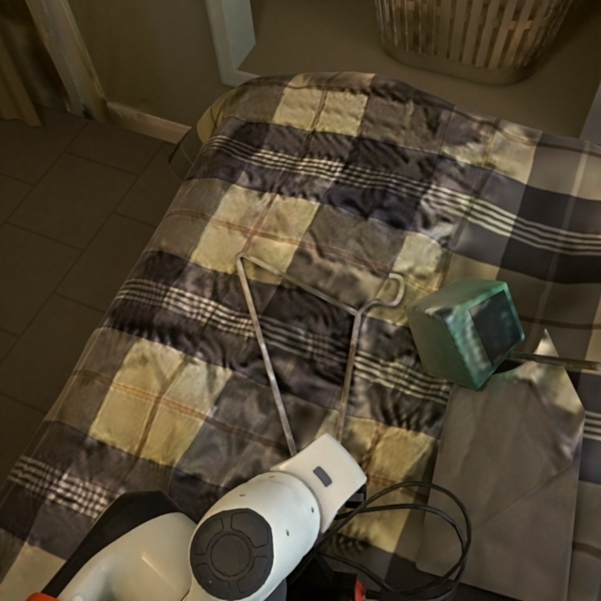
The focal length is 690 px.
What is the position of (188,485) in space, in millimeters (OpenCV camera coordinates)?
(-144, 237, 889)

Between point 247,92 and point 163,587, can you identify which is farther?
point 247,92

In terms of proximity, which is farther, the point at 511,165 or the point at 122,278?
the point at 122,278

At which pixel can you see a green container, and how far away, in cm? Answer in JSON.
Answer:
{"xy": [455, 330], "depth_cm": 85.1}

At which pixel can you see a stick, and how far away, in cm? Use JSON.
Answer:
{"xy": [559, 360], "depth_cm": 79.9}

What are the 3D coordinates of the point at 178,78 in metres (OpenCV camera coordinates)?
(-0.359, -0.650, 2.028)

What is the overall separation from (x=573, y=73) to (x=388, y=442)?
4.305 ft

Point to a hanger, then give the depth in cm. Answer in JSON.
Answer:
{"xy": [247, 293], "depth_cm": 103.6}

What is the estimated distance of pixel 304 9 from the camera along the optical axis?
79.16 inches

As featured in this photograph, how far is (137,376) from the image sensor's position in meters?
0.995

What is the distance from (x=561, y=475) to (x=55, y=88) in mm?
2086

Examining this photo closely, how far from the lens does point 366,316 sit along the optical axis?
102.2cm

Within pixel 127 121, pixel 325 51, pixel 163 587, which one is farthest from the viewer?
pixel 127 121

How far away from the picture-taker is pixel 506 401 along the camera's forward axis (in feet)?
2.787

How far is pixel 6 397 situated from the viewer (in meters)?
1.823

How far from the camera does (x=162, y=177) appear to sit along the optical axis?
220.1 centimetres

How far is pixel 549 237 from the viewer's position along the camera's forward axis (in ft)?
3.567

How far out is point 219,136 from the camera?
1228mm

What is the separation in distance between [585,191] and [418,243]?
11.05 inches

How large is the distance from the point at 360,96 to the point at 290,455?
2.062ft
